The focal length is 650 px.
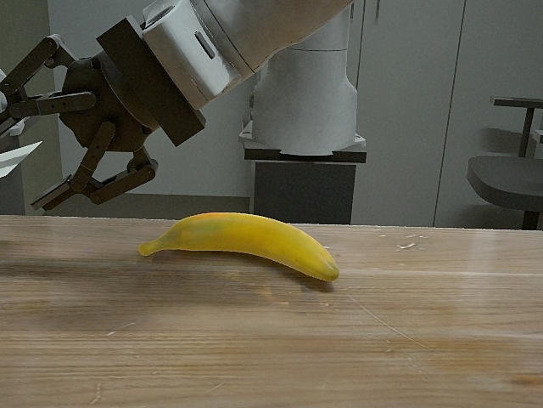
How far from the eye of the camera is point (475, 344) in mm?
473

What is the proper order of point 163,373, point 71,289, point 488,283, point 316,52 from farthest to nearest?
point 316,52 → point 488,283 → point 71,289 → point 163,373

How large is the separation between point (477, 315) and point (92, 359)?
29.2 cm

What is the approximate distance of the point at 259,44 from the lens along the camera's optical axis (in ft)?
1.592

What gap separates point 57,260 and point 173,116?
0.653 feet

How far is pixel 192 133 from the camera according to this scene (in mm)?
460

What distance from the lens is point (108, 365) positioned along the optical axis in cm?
42.6

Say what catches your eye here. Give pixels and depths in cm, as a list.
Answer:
- yellow banana [255, 241]: 58.1 cm

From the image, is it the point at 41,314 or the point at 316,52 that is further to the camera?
the point at 316,52

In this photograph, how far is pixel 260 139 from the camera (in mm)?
927

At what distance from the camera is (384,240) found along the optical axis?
64.8 cm

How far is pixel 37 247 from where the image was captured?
593mm

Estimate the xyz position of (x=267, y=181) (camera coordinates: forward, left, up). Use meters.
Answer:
(0.908, 0.005, 0.031)

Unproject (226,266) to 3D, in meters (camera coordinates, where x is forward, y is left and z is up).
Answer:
(0.576, 0.040, -0.055)

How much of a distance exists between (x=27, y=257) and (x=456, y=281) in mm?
375

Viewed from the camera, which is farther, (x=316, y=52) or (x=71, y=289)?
(x=316, y=52)

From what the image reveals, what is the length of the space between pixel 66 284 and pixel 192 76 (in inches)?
8.27

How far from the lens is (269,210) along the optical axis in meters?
0.922
